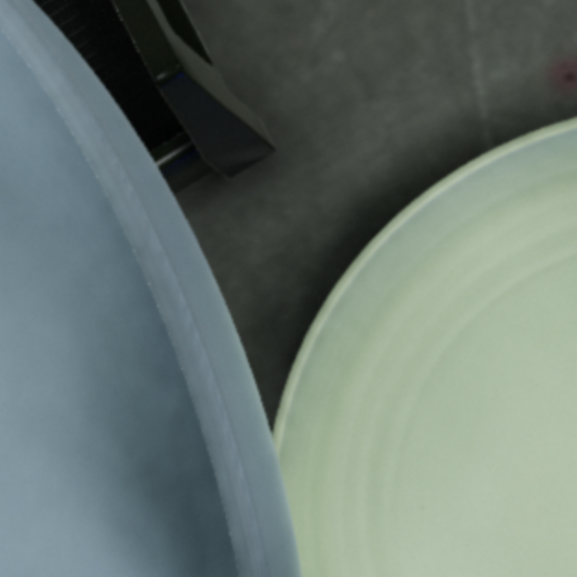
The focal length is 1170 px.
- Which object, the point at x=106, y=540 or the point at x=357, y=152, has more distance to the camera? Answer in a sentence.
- Of the point at x=106, y=540 and the point at x=357, y=152, the one with the larger depth is the point at x=357, y=152.
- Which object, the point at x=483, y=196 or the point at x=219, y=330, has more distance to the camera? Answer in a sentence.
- Of the point at x=483, y=196 and the point at x=219, y=330, the one with the larger depth is the point at x=483, y=196.
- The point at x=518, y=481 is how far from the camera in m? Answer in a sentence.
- Relative to the camera, the point at x=518, y=481 sits at a depth of 0.298 m.
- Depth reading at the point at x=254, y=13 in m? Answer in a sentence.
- As far as I can tell, the point at x=254, y=13 is 0.336 m from the camera.
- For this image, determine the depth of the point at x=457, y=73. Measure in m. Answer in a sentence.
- The depth at the point at x=457, y=73 is 0.319 m.
